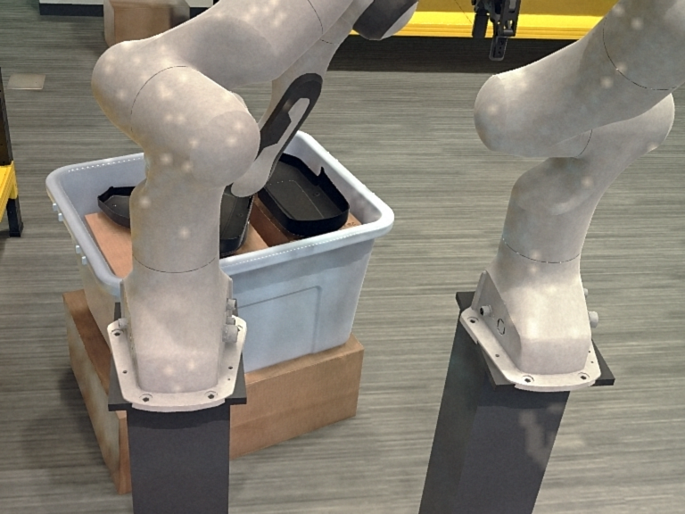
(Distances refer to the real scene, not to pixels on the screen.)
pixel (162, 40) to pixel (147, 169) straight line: 480 millimeters.
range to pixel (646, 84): 933 millimeters.
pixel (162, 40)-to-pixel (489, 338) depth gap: 232 millimeters.
